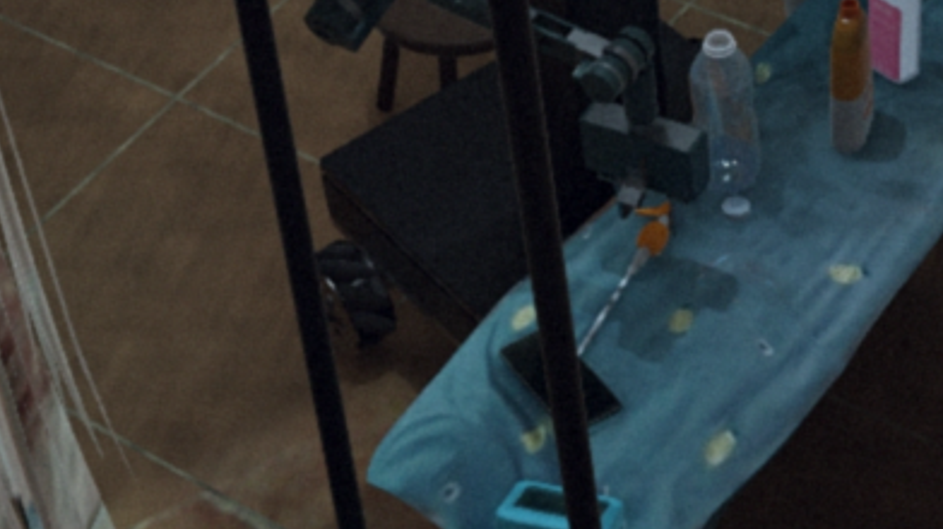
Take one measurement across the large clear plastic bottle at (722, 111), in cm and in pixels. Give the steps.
Real span: about 7.3 cm
Endpoints: (693, 114), (752, 109)
Span in pixels = sqrt((752 - 693)^2 + (114 - 109)^2) = 59 px
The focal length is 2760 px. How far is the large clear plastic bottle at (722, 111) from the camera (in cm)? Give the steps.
Distance = focal length * real span / span in pixels = 2760 * 7.3 / 59 = 341.5 cm
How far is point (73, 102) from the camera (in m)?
4.52
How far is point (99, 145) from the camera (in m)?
4.43
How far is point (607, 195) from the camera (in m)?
3.70
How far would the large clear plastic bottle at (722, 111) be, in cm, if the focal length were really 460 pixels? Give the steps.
Distance = focal length * real span / span in pixels = 460 * 7.3 / 59 = 56.9 cm
